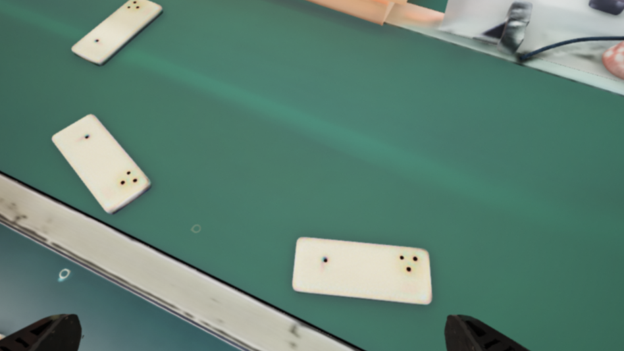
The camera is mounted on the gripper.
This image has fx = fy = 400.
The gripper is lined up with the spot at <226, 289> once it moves 5.5 cm left and 18.5 cm down.
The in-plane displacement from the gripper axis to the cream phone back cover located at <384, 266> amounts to 8.5 cm right and 17.1 cm down.
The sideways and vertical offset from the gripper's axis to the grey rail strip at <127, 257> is 14.9 cm left and 17.0 cm down.
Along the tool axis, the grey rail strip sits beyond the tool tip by 19.2 cm.
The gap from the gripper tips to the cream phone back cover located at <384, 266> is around 26.4 cm.
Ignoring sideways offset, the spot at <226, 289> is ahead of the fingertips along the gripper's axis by 16.8 cm.
